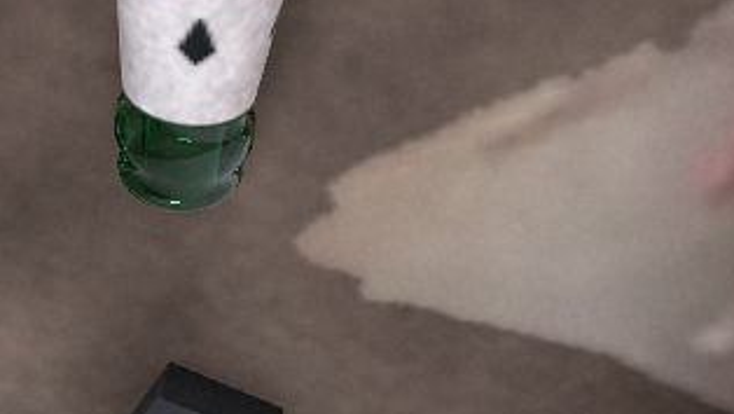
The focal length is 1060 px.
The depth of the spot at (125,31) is 8 in.
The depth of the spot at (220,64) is 8 in.
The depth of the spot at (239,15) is 7 in.
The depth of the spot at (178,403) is 12 in.
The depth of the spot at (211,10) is 7 in.
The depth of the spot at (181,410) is 12 in.
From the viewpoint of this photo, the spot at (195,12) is 7 in away.
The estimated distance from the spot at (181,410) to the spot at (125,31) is 5 in.
